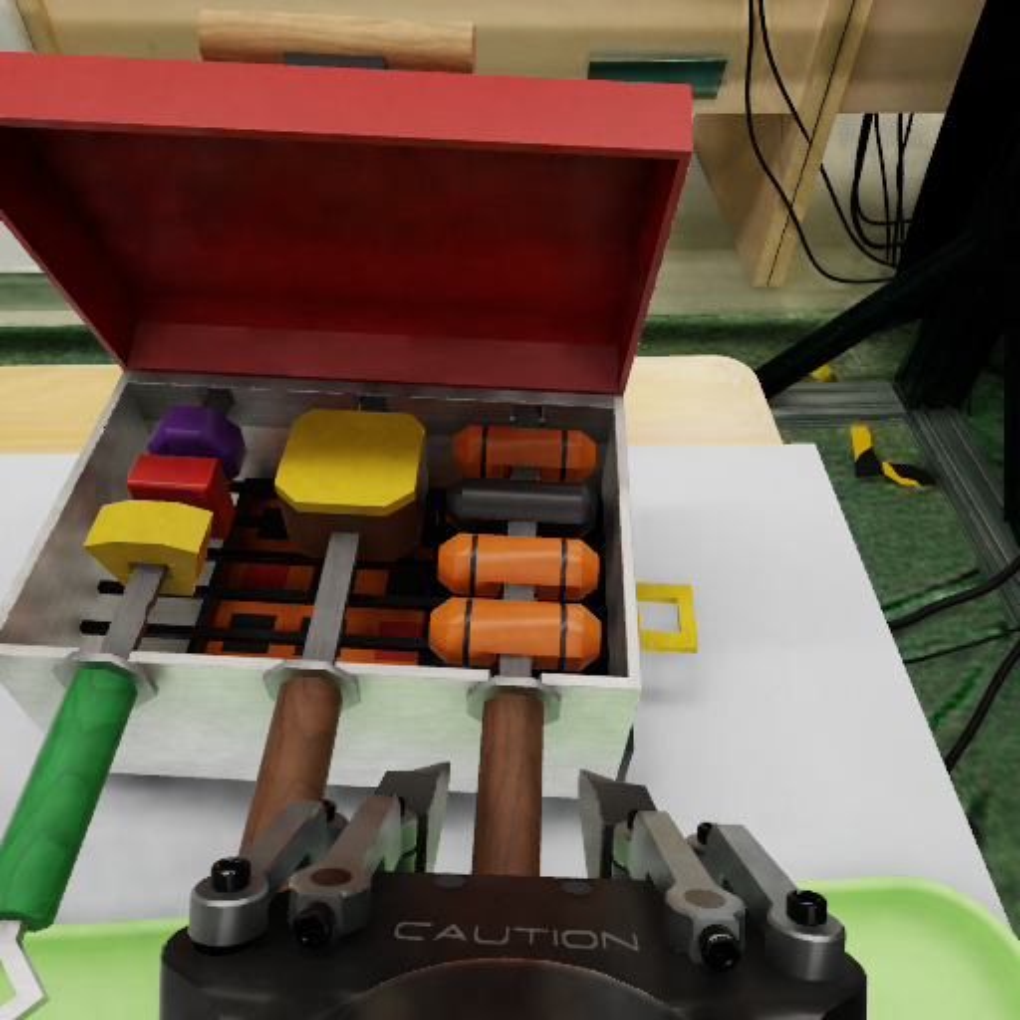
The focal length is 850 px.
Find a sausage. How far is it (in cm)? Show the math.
Pixel: (469, 558)
Edges: (438, 562), (597, 571)
Span in the image = sqrt((597 - 438)^2 + (571 - 562)^2) = 159 px
Physical span ≈ 5.3 cm
Depth = focal length * physical span / span in the image = 850 * 5.3 / 159 = 28.3 cm
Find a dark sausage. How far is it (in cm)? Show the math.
Pixel: (564, 503)
Edges: (446, 503), (597, 511)
Span in the image = sqrt((597 - 446)^2 + (511 - 503)^2) = 151 px
Physical span ≈ 5.4 cm
Depth = focal length * physical span / span in the image = 850 * 5.4 / 151 = 30.4 cm
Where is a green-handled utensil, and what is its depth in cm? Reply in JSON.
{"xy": [36, 877], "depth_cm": 21.4}
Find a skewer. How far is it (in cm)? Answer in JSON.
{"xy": [510, 698], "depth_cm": 24.9}
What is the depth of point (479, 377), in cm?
33.8
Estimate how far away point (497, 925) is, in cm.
12.1
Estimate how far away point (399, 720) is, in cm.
27.6
